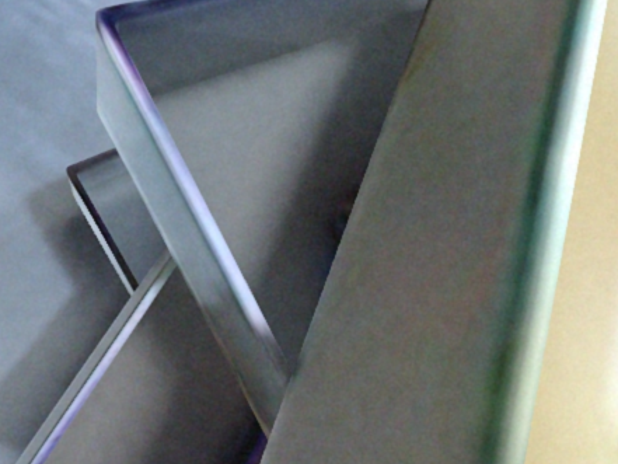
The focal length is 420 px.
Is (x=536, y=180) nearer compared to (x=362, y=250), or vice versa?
(x=536, y=180)

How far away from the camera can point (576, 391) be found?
0.488 ft

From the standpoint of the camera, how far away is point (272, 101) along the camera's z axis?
18.0 centimetres

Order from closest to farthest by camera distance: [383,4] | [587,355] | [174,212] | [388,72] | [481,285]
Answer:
[481,285], [174,212], [587,355], [383,4], [388,72]

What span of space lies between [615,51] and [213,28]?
0.18 metres

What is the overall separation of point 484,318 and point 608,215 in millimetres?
144

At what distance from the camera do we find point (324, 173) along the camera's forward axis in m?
0.19

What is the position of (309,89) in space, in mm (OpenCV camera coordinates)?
(0, -65, 189)

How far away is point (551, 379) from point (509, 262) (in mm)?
105

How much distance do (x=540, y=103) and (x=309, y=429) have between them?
7.6 centimetres

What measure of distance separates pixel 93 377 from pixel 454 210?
0.422ft

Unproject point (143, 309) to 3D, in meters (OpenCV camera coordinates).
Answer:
(-0.060, 0.028, 0.150)

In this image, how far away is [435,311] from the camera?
0.236 feet

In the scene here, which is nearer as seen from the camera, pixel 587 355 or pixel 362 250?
pixel 362 250

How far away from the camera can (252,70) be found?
177 mm

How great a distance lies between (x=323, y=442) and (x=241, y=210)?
103 mm

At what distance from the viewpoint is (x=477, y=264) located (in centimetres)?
6.9

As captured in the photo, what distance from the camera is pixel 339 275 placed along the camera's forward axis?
0.11 m

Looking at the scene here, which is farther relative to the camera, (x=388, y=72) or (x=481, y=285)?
(x=388, y=72)

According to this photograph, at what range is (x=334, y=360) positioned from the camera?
0.299ft

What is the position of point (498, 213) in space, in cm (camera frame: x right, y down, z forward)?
(3.1, -0.3, 7.0)

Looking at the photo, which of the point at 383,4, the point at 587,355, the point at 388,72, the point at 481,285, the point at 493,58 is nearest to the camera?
the point at 481,285

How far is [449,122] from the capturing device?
9.5cm
